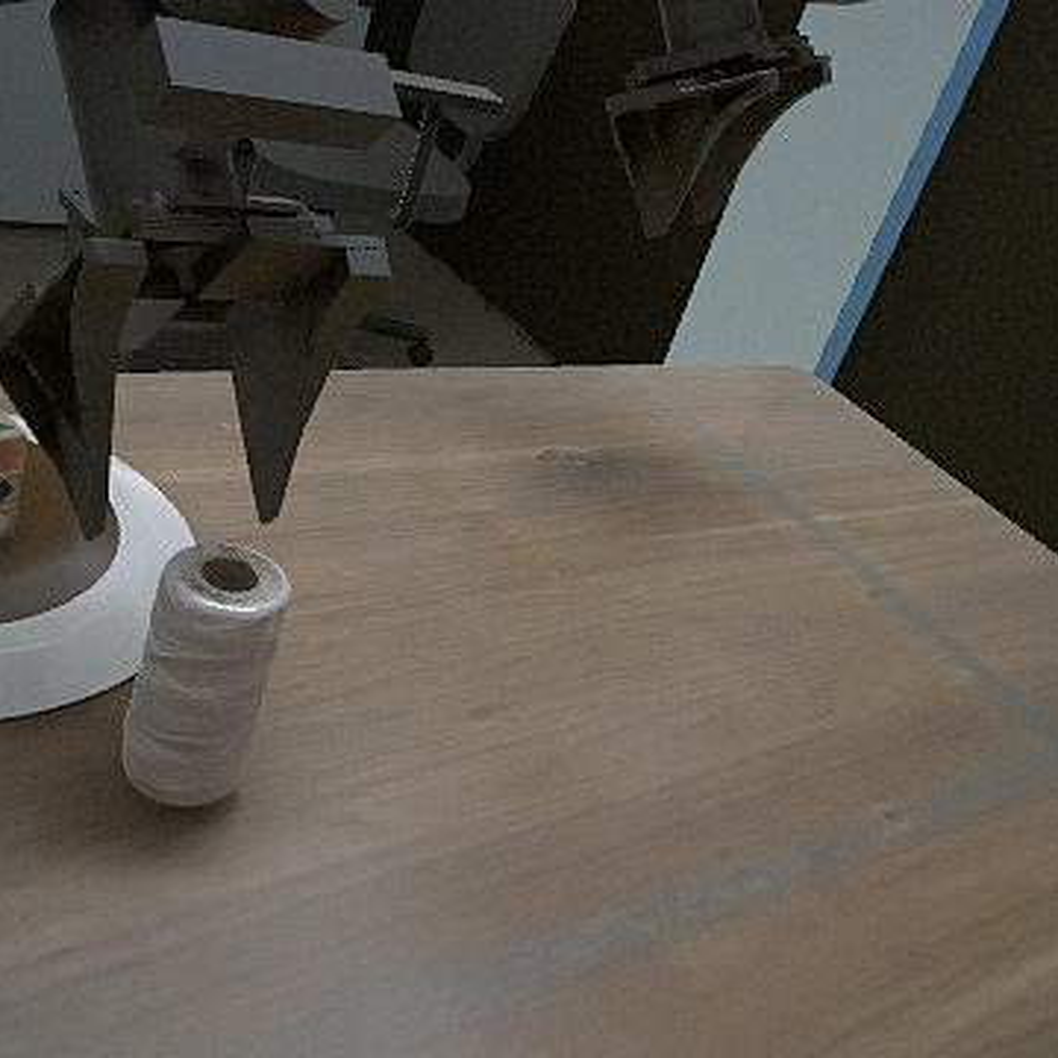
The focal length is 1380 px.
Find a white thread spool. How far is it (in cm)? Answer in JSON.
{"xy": [186, 759], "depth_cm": 53.7}
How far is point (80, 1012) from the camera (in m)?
0.47
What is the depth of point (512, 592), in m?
0.77
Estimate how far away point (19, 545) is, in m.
0.64
